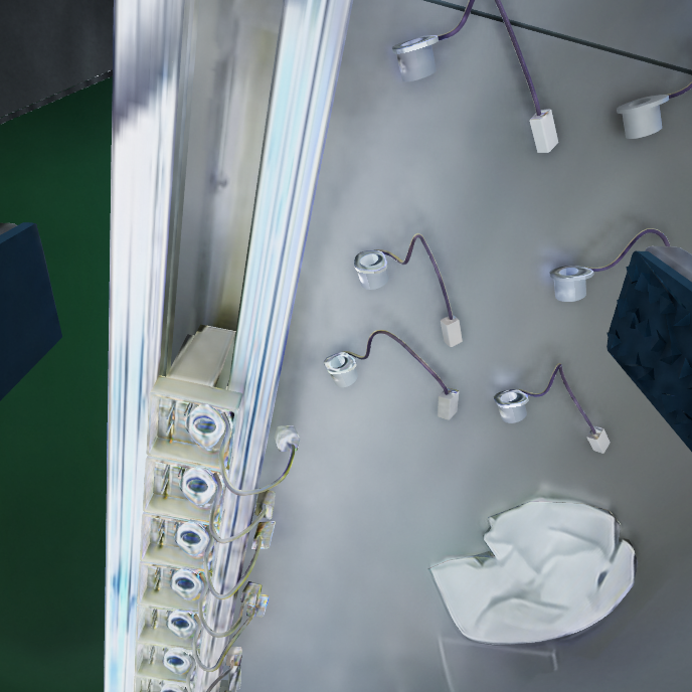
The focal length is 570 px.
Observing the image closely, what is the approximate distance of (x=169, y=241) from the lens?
12.47 inches

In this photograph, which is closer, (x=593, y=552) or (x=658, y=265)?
(x=658, y=265)

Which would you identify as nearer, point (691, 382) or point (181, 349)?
point (691, 382)

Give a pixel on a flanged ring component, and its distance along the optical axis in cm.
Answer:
[207, 420], 36.2 cm

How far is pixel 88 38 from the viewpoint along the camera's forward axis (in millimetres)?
802

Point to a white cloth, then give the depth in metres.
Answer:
[532, 590], 0.595 metres

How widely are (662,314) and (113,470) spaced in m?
0.38

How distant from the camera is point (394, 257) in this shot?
42.4 centimetres

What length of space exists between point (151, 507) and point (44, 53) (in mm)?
723

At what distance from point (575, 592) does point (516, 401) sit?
255 mm

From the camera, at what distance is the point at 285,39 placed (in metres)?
0.27

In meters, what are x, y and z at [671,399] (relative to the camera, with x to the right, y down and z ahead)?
(0.045, 0.008, 0.079)

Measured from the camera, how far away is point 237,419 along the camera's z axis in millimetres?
360

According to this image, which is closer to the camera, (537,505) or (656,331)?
(656,331)

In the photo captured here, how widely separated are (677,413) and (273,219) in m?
0.26

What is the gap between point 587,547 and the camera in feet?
1.91

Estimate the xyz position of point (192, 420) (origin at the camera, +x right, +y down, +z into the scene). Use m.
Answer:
(-0.092, 0.045, 0.344)

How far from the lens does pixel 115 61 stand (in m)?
0.27

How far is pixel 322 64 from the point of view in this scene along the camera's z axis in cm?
27.0
